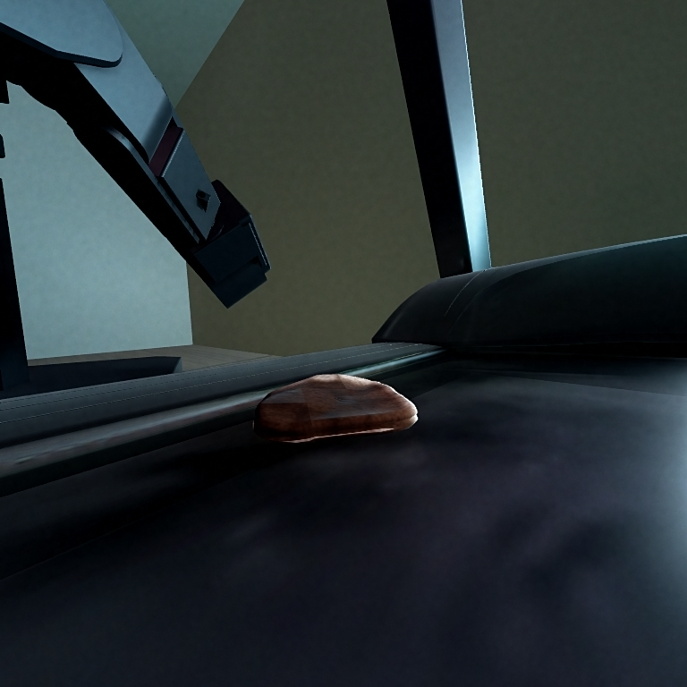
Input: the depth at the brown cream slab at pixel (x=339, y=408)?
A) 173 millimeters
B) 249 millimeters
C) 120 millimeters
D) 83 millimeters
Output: A) 173 millimeters
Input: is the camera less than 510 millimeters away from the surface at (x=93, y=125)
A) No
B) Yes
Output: B) Yes
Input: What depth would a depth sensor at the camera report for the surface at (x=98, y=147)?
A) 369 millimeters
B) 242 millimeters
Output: B) 242 millimeters
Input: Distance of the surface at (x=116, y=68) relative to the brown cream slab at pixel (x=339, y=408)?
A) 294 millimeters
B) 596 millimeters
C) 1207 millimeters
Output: A) 294 millimeters
